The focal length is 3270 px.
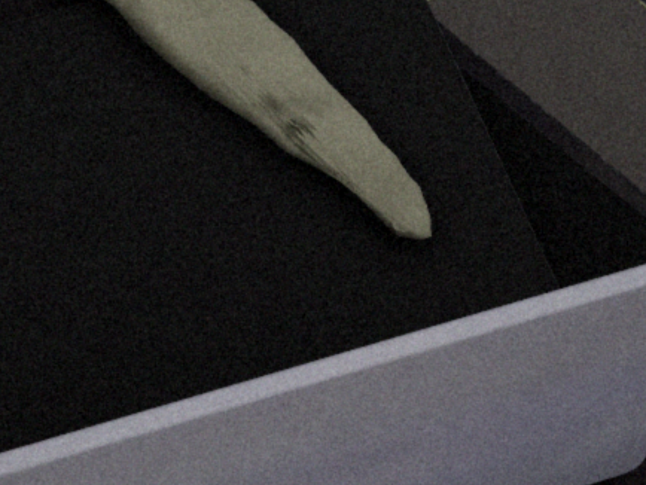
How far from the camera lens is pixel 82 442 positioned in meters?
0.942

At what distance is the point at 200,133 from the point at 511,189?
0.123 m

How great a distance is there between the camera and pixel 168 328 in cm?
122.4

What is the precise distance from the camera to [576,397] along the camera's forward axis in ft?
3.546

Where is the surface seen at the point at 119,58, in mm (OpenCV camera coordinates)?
(-80, -72, 1285)

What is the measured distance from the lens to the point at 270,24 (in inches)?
50.26

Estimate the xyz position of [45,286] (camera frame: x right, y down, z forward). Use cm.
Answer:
(-10.4, 1.7, 123.0)

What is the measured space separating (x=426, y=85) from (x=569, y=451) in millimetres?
199

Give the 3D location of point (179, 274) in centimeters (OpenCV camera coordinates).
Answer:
(-5.4, 1.2, 123.6)

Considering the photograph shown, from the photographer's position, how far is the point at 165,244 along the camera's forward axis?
1243 millimetres

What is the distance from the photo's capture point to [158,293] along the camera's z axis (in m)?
1.231

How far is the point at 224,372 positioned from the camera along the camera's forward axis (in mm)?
1216

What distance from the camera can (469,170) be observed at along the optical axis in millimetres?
1269

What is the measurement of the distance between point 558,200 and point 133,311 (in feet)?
0.586

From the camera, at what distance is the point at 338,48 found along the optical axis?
50.94 inches
